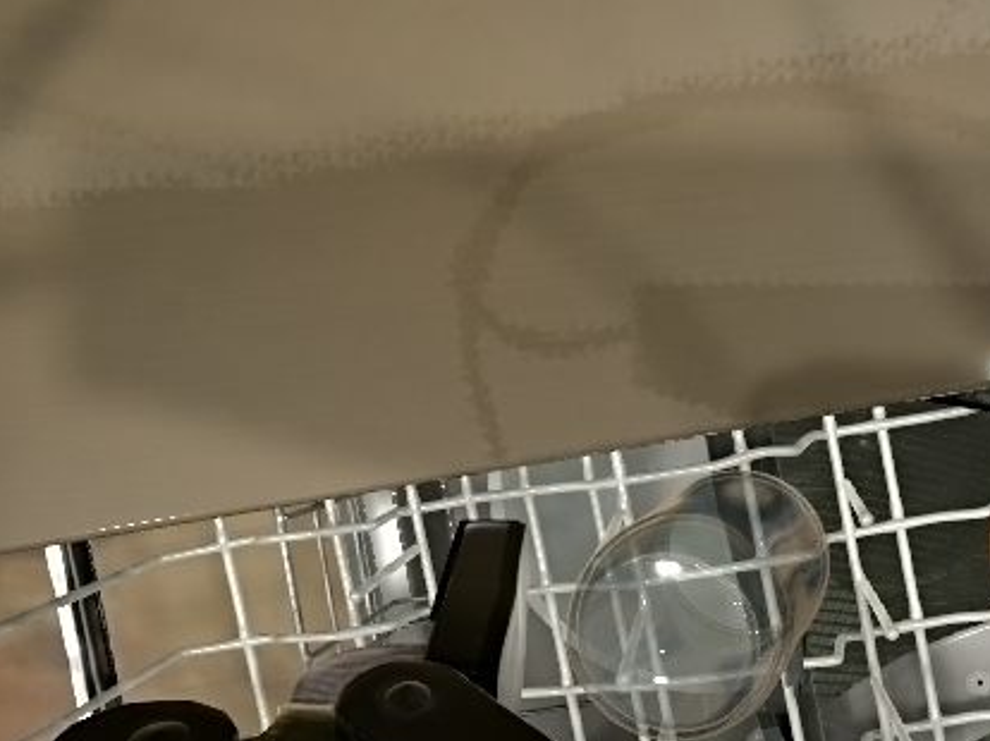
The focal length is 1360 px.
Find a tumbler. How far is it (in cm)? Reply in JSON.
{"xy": [732, 622], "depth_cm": 38.3}
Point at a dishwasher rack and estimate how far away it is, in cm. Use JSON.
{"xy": [933, 701], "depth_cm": 54.3}
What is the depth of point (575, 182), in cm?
21.5
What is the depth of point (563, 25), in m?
0.213
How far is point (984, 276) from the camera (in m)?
0.212
